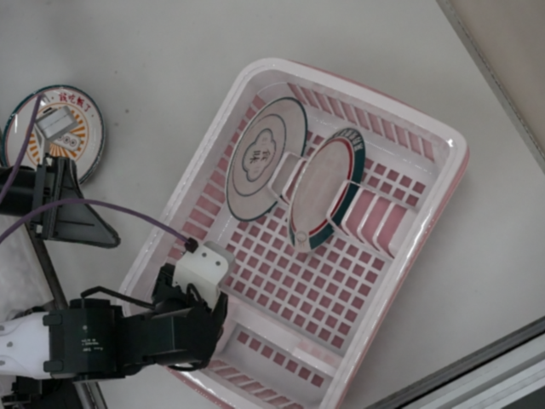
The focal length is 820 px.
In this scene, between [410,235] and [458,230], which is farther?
[458,230]

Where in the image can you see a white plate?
[247, 197]

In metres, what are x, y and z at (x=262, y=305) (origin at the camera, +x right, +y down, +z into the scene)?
(-0.014, 0.142, 1.152)

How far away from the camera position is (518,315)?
1.064m

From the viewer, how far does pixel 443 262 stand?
3.621 feet

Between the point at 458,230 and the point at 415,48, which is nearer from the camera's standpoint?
the point at 458,230

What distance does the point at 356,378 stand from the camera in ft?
3.611

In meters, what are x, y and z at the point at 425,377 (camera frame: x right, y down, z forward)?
(0.205, 0.233, 1.098)

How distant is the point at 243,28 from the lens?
1.260 m

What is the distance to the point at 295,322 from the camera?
44.68 inches

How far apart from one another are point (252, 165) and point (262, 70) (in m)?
0.126

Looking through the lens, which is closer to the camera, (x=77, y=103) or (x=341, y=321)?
(x=341, y=321)

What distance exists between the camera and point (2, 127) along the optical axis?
4.383ft

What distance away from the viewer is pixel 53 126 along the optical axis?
3.120ft

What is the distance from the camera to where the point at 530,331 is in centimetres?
106.7

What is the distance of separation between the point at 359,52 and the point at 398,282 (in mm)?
395

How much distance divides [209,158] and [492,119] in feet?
1.297

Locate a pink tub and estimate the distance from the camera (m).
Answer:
(462, 171), 0.976 m

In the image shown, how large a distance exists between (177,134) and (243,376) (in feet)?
1.260
